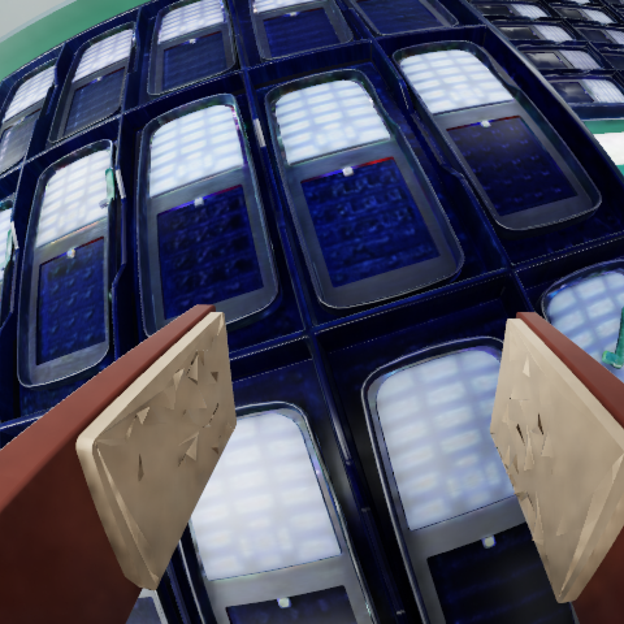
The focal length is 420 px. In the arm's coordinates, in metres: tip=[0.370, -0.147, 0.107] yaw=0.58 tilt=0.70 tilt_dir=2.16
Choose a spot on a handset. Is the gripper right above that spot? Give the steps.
Handset: pixel (31, 94)
Spot straight below the gripper: (366, 417)
Error right in the image ≈ -0.243 m
Error up in the image ≈ 0.200 m
Image right, in the arm's axes = (cos(yaw), sin(yaw)) = (cos(0.58), sin(0.58)) = (0.836, 0.548)
Image up, in the arm's axes = (-sin(yaw), cos(yaw)) = (-0.548, 0.836)
Move = error right * image right + error up * image up = -0.243 * (0.836, 0.548) + 0.200 * (-0.548, 0.836) = (-0.313, 0.034) m
Target = tip + move = (0.370, -0.147) + (-0.313, 0.034) = (0.057, -0.113) m
Distance to move = sqrt((-0.313)^2 + 0.034^2) = 0.315 m
Lined up (within 0.02 m)? 0.315 >= 0.02, so no
